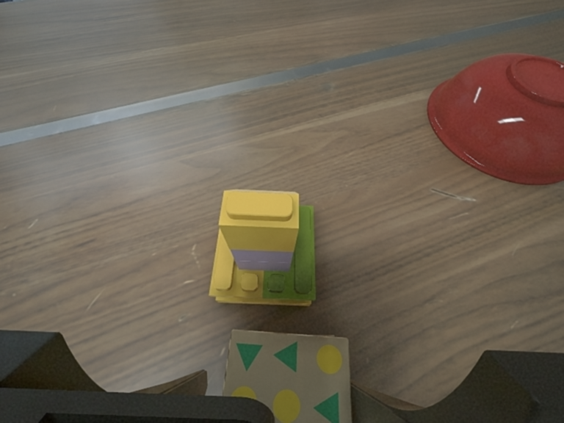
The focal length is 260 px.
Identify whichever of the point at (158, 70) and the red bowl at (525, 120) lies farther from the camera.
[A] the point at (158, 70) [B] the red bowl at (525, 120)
A

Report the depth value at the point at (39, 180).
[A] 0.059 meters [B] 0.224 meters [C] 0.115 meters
B

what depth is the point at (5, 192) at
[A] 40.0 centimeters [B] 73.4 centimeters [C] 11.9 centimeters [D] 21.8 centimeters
D

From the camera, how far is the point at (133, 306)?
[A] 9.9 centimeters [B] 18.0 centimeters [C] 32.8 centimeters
B

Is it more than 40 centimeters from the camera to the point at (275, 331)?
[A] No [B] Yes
A

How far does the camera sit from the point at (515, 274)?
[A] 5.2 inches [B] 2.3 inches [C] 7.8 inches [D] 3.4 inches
C

